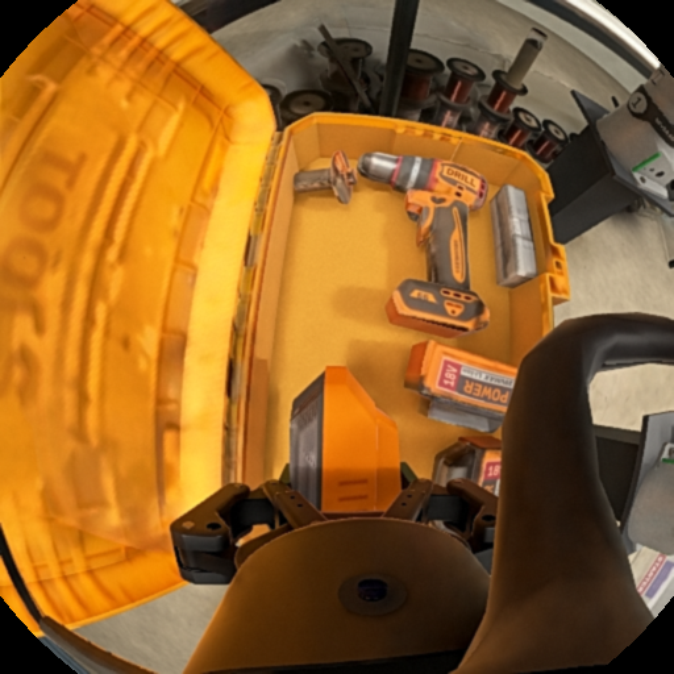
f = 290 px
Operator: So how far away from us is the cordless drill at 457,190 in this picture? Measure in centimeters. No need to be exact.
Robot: 29
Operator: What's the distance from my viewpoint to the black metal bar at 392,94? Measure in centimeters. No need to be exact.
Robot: 70
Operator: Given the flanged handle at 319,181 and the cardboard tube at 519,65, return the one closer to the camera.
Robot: flanged handle
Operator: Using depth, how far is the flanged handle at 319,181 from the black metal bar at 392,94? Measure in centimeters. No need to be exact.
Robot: 74
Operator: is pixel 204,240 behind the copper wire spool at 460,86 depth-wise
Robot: No.
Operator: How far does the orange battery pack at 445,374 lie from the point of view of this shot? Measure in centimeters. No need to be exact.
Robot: 25
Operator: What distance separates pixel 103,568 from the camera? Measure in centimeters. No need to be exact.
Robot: 13
